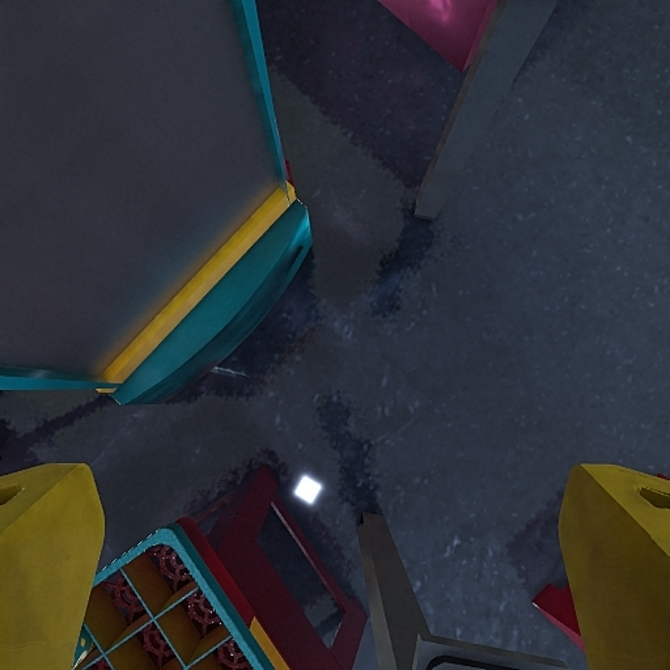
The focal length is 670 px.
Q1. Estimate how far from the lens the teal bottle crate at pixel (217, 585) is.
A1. 73.2 centimetres.

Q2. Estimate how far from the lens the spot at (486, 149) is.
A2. 134.4 centimetres.

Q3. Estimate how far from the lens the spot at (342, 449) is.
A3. 129.0 centimetres.

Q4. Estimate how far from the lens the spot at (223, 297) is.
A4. 106.6 centimetres.

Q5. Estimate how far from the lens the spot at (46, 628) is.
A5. 8.1 centimetres.

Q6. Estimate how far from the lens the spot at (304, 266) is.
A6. 132.2 centimetres.

